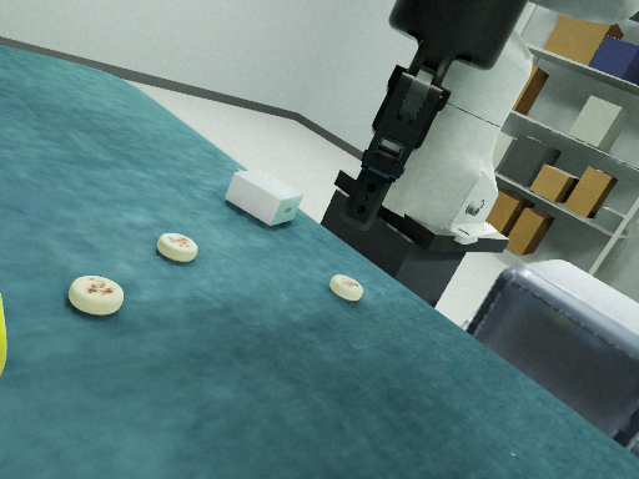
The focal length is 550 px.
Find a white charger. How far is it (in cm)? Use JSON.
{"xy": [272, 201], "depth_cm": 48.2}
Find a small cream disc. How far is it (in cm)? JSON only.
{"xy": [109, 299], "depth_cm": 27.8}
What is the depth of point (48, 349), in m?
0.242
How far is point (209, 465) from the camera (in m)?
0.221
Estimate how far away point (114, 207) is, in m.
0.395
